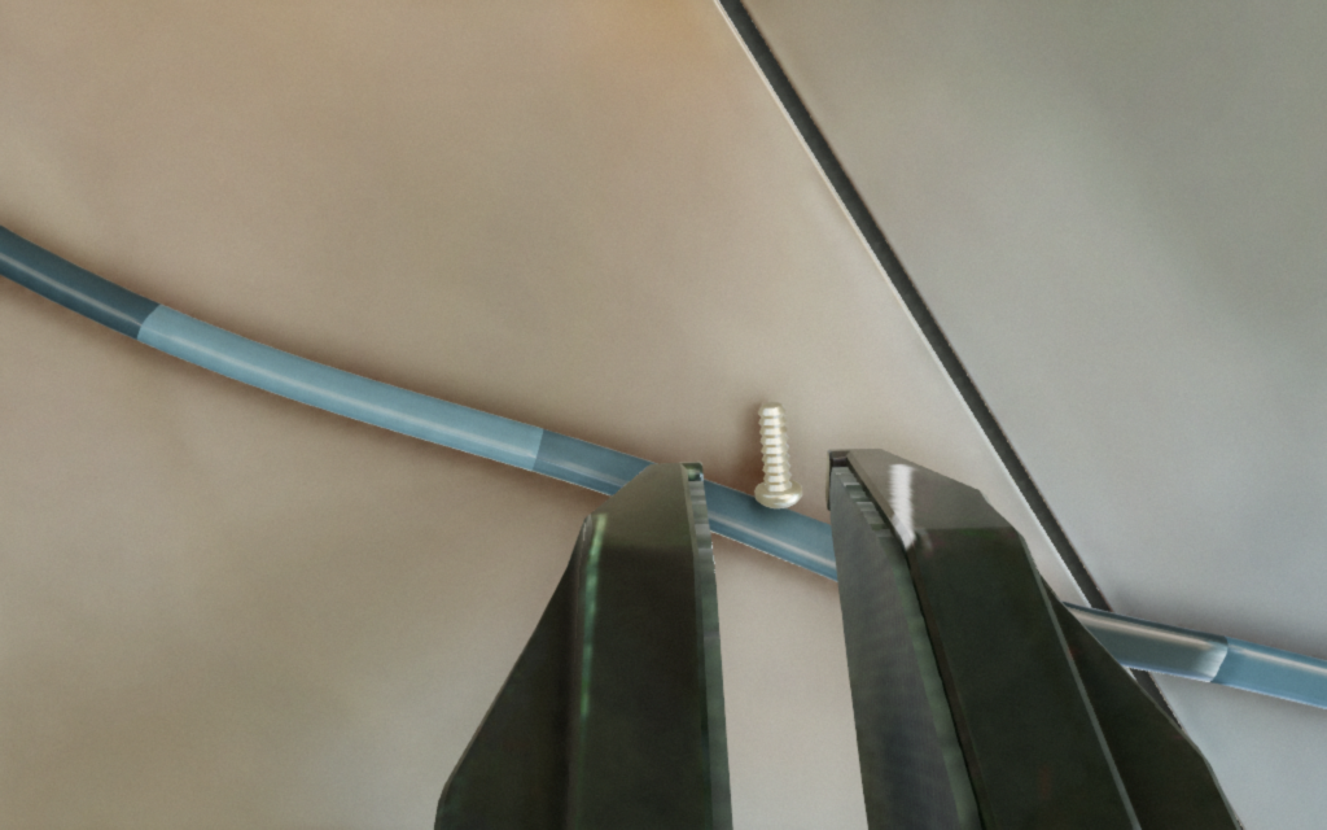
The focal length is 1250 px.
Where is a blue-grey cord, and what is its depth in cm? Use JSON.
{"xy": [258, 371], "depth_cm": 11.2}
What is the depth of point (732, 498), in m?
0.120
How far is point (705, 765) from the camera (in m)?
0.063
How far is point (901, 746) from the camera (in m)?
0.075
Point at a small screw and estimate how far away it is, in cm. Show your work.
Position in the image: (775, 419)
Opposite edges: (778, 402), (778, 508)
Span in pixels = 508 - 402 = 106 px
Real span ≈ 1.0 cm
Depth = focal length × real span / span in pixels = 1250 × 1.0 / 106 = 11.8 cm
